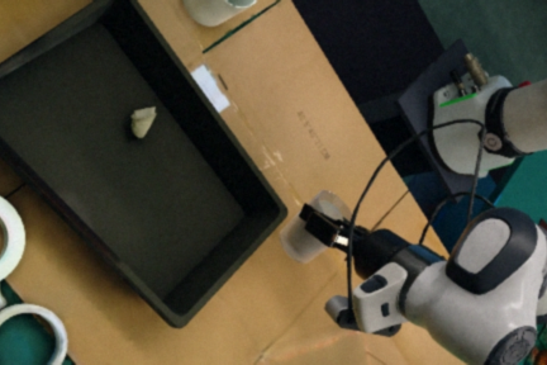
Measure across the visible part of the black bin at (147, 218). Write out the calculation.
Physical span ≈ 38.2 cm
Edges: (31, 41), (248, 258)
Apparent span = √((248 - 31)² + (258 - 41)²) = 307 px
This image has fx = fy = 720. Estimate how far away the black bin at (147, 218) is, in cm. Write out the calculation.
Distance = focal length × physical span / apparent span = 720 × 38.2 / 307 = 89.6 cm
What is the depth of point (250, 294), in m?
1.05
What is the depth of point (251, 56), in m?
1.10
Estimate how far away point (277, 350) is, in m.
1.06
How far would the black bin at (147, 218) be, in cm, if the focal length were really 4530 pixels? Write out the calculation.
Distance = focal length × physical span / apparent span = 4530 × 38.2 / 307 = 563.7 cm
